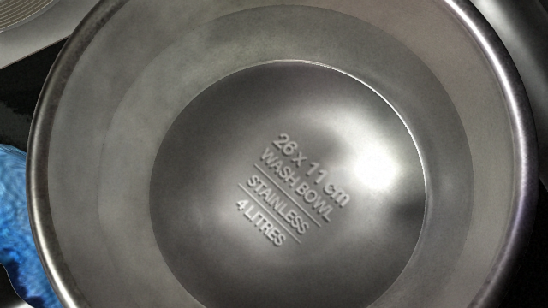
Operator: Compute the depth of pixel [479, 262] in camera coordinates. Tell me briefly.
Robot: Close to 15.7 inches.
Operator: Estimate how far from the lens pixel [546, 209] is. Tell me briefly.
Robot: Estimated at 21.2 inches.
Operator: Need depth of pixel [455, 64] from the camera. Tell me briefly.
Robot: 17.1 inches, roughly.
Operator: Tell me whether pixel [35, 286] is closer to the camera than pixel [68, 39]. Write 1 for yes and 0 for no.
Robot: 0
